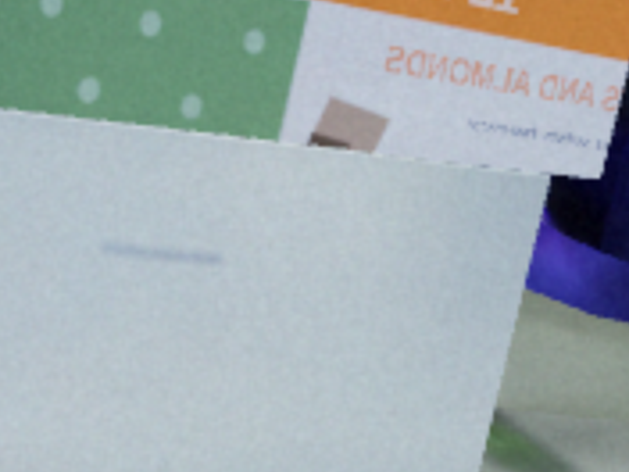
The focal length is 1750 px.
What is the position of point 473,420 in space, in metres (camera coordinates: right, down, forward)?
(0.058, 0.067, 0.635)

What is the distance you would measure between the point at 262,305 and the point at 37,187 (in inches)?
3.43

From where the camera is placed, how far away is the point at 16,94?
0.546 metres

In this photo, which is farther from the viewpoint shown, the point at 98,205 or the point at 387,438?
the point at 387,438

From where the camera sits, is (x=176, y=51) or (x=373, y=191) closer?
(x=176, y=51)

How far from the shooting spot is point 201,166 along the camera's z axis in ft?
1.874

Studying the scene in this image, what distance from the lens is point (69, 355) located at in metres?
0.581

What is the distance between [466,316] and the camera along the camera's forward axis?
0.619 meters

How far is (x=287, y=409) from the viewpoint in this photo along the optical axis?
0.611 meters

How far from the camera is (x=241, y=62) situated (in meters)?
0.563

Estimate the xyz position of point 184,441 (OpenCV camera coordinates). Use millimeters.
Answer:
(-44, 69, 603)

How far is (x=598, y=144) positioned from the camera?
2.004 feet

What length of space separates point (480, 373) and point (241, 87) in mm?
143

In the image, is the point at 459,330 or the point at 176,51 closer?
the point at 176,51

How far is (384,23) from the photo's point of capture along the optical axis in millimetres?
572

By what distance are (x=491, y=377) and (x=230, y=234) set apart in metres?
0.116

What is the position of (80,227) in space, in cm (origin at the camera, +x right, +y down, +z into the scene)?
(-7.4, -0.3, 56.6)

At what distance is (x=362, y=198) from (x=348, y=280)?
0.030 m

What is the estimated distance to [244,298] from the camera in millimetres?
592

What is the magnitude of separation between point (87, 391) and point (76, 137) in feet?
0.287

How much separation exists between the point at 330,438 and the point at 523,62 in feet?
0.486
